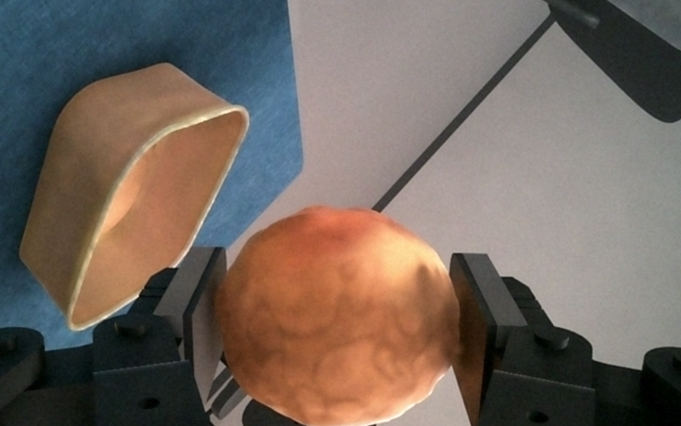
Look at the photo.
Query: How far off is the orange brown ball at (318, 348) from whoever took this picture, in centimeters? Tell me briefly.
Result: The camera sees the orange brown ball at (318, 348) at a depth of 12.6 cm.
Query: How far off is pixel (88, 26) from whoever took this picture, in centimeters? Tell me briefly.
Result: The camera sees pixel (88, 26) at a depth of 35.2 cm.
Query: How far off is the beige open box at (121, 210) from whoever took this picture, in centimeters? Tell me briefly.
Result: The camera sees the beige open box at (121, 210) at a depth of 51.2 cm.
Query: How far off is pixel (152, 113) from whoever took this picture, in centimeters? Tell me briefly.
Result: The camera sees pixel (152, 113) at a depth of 38.2 cm.
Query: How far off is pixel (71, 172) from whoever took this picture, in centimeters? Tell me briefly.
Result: The camera sees pixel (71, 172) at a depth of 38.5 cm.
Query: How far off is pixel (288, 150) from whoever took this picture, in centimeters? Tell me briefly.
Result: The camera sees pixel (288, 150) at a depth of 74.2 cm.
